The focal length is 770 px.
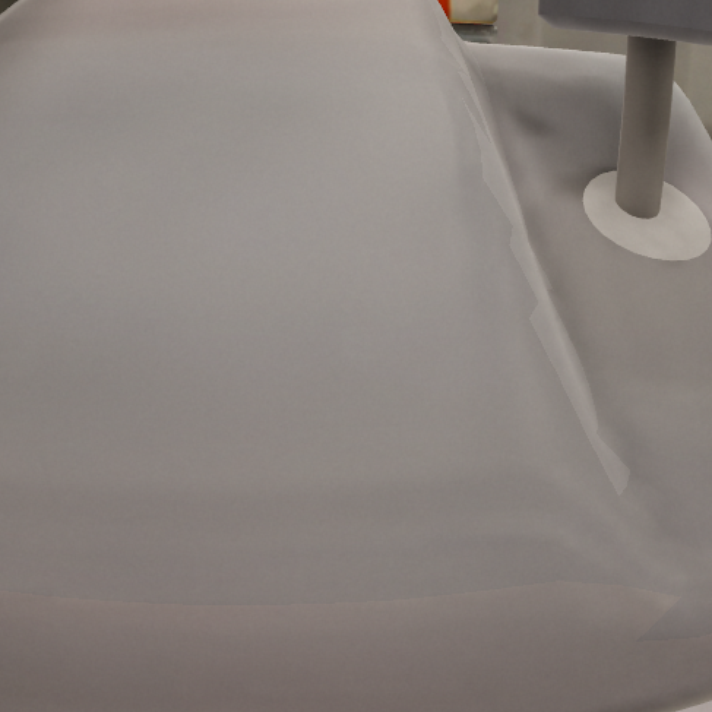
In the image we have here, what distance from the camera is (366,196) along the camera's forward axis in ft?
0.201

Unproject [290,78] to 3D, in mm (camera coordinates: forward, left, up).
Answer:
(73, 6, 28)

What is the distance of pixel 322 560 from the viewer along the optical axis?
4.1cm

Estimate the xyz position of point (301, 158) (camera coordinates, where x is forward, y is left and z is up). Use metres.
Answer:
(0.064, 0.005, 0.017)

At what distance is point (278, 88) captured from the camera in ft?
0.235

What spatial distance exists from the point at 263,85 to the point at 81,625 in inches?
2.11

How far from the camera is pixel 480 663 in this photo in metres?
0.041

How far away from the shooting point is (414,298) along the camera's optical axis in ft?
0.177

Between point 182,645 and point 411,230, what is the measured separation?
0.035 metres

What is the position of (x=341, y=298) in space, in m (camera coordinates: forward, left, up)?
(0.054, 0.001, 0.004)

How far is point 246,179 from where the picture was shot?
0.204ft

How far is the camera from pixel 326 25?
83mm

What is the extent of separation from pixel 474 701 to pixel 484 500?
0.012m

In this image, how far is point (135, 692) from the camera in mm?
39

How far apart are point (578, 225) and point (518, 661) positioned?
6.1cm

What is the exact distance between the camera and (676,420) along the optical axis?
64 mm

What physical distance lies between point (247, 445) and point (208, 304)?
12 millimetres

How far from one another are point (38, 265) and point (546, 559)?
42 mm
